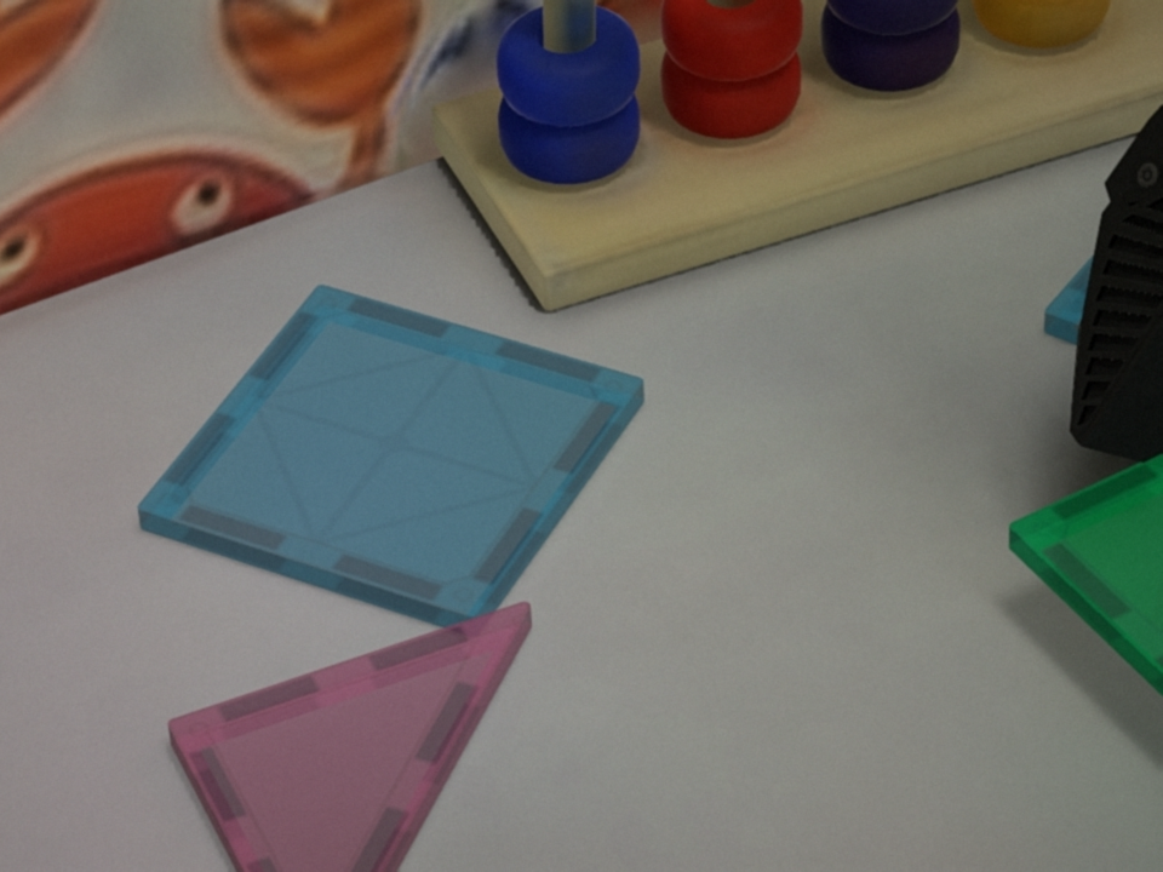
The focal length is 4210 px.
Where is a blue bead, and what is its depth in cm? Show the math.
Location: (566, 99)
Edges: (496, 67), (640, 64)
Size in the image = √((640 - 496)² + (67 - 64)²) = 144 px
True size ≈ 3.0 cm
Distance from the camera = focal length × true size / size in the image = 4210 × 3.0 / 144 = 87.7 cm
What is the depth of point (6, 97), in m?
0.85
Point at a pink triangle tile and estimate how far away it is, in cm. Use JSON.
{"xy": [274, 751], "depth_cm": 77.2}
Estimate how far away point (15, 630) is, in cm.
80.8
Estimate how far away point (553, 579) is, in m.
0.81
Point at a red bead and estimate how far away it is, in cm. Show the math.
Location: (689, 45)
Edges: (662, 40), (800, 40)
Size in the image = 800 - 662 = 138 px
True size ≈ 2.9 cm
Distance from the camera = focal length × true size / size in the image = 4210 × 2.9 / 138 = 88.5 cm
